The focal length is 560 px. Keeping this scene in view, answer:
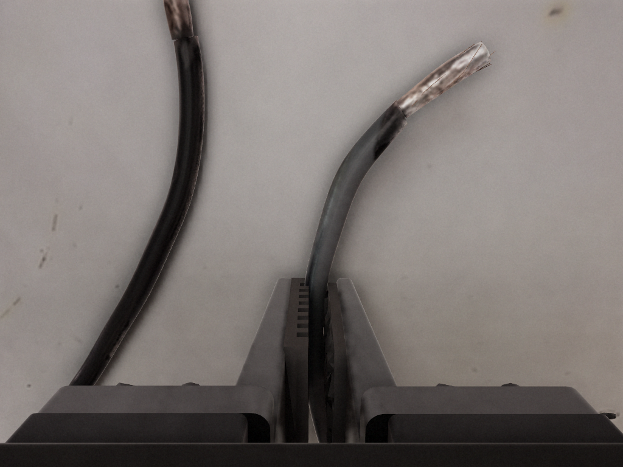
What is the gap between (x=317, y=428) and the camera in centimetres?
13.2

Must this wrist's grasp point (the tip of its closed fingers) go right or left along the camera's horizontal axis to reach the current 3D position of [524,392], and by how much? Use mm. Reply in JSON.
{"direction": "right", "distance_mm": 24}

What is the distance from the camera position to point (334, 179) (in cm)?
12.0

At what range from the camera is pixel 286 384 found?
93 mm

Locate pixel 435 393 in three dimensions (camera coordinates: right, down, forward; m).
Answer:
(0.014, 0.018, 0.064)

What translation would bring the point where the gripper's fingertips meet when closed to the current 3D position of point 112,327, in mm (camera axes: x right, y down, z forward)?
(-50, 2, 8)

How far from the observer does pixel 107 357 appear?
14.3 centimetres

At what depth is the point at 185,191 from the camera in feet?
0.436

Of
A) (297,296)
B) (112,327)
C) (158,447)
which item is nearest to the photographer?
(158,447)

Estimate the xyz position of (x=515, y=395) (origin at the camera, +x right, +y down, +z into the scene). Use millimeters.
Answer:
(23, 18, 63)

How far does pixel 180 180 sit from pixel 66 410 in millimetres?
79

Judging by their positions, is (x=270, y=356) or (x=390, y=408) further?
(x=270, y=356)

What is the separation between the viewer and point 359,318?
0.105 meters

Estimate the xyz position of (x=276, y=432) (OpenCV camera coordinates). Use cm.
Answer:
(-0.4, 2.5, 7.1)

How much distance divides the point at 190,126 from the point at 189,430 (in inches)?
3.41

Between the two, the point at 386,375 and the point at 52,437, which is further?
the point at 386,375

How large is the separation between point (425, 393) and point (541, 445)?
0.016 meters

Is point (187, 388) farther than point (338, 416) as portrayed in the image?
No

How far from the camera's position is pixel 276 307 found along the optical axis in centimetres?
11.0

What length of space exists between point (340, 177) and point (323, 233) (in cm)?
1.3

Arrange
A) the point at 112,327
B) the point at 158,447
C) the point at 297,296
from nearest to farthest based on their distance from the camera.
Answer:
the point at 158,447
the point at 297,296
the point at 112,327

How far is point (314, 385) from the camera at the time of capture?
0.129 metres

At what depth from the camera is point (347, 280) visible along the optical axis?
0.128 meters

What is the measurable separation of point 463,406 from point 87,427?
4.0 cm

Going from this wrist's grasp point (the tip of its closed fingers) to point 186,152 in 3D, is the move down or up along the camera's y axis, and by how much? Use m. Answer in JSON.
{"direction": "up", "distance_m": 0.041}

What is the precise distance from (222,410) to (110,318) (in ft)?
0.297

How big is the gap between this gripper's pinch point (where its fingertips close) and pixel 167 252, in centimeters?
4.0
